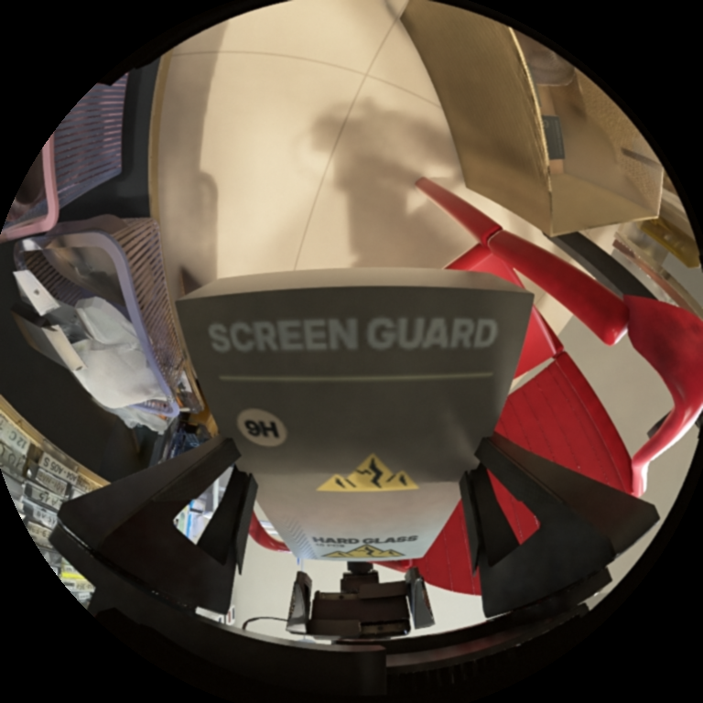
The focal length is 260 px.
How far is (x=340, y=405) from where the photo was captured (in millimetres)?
67

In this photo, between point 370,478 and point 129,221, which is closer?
point 370,478

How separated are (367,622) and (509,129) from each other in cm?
55.4

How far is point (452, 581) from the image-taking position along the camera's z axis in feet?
0.961

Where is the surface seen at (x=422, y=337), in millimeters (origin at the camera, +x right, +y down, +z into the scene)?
(16, -3, 58)

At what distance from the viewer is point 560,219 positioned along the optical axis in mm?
213

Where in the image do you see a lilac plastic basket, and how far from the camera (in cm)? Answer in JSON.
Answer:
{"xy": [154, 309], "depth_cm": 30.2}

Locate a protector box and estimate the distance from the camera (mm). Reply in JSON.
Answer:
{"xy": [302, 354], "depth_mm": 60}

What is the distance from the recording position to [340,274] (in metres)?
0.066

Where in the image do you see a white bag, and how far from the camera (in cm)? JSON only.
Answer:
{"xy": [115, 328], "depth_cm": 23.3}

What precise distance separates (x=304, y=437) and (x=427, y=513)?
74 millimetres

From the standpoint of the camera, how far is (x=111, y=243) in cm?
16.4

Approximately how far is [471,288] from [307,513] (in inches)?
4.37

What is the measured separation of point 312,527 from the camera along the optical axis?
0.352ft

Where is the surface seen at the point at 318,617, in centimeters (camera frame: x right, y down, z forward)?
(-3.4, 27.3, 15.8)

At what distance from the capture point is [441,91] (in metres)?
0.231

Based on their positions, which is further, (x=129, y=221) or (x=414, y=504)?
(x=129, y=221)

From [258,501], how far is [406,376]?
0.294ft

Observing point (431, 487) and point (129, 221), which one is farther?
point (129, 221)

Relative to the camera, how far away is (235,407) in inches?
2.73
